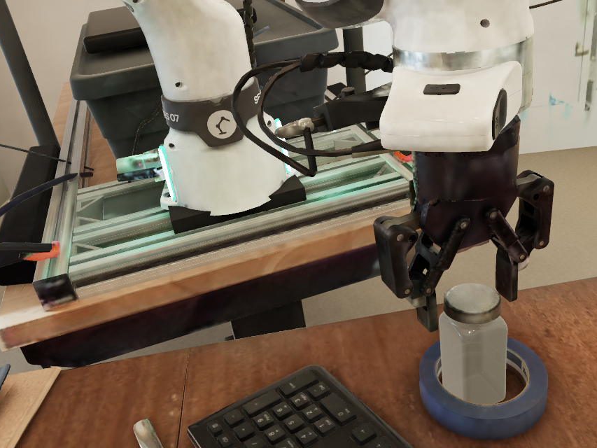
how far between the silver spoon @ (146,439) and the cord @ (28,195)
430 mm.
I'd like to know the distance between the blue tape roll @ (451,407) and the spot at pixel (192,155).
408 mm.
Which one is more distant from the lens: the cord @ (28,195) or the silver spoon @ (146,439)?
The cord.
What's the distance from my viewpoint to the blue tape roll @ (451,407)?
476 mm.
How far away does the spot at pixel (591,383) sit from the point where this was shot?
505 mm.
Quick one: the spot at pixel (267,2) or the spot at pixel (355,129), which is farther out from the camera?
The spot at pixel (267,2).
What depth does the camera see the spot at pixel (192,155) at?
696 mm.
